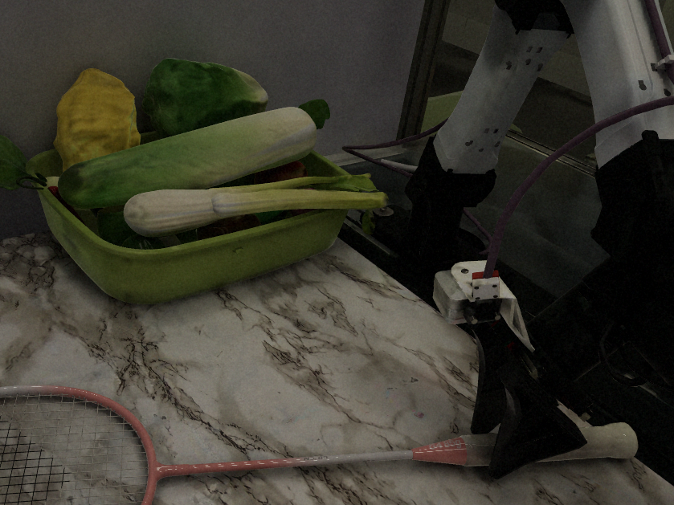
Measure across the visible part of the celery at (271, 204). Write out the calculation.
Physical span: about 30.0 cm
Endpoints: (124, 207), (387, 203)
Apparent span = sqrt((387 - 124)^2 + (207 - 203)^2) = 263 px
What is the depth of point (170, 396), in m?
0.624
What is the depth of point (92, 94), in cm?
79.0
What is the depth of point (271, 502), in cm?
54.0
